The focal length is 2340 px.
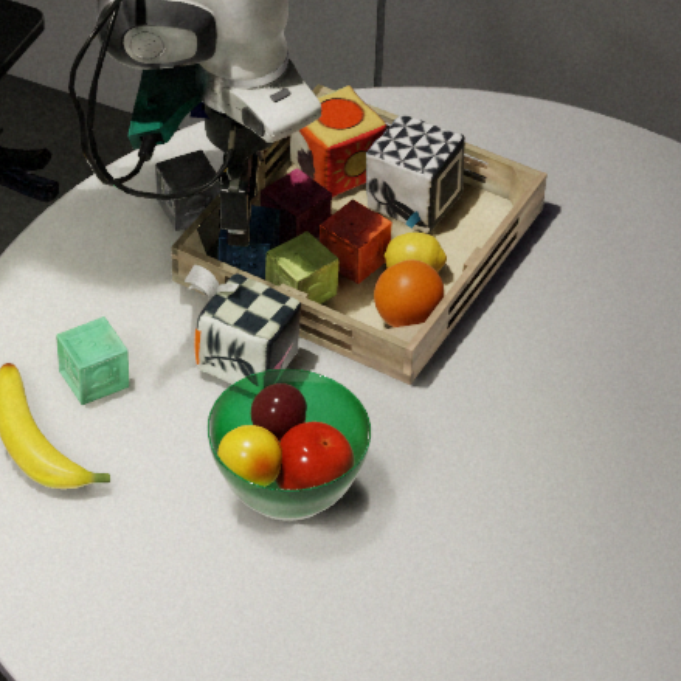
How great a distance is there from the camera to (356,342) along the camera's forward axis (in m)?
2.330

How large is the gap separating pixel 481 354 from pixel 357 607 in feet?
1.130

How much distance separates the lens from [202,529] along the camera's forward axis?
7.218 ft

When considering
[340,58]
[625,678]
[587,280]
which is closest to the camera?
[625,678]

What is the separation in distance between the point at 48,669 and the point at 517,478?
0.489 m

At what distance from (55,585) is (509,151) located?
75.7 cm

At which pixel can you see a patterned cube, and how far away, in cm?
(433, 171), 242.5 cm

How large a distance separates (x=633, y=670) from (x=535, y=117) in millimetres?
752

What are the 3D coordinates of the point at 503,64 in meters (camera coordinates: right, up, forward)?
(0.230, 0.390, 3.310)

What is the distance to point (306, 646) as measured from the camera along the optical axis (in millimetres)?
2111

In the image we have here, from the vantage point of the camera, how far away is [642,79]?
322.1 cm

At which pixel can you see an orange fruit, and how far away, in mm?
[413,292], 2331 mm

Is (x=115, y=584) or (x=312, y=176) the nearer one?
(x=115, y=584)

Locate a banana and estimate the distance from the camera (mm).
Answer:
(8,393), 2266 mm

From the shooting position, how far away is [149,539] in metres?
2.191

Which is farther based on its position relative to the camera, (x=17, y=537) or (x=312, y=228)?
(x=312, y=228)

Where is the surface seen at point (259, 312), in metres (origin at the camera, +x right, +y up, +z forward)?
(-0.079, 0.027, 2.284)

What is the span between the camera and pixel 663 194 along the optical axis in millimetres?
2537

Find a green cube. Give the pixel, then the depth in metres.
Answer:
[104, 371], 2.286 metres

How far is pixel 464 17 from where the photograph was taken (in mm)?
3283

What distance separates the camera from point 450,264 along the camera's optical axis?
244.7cm
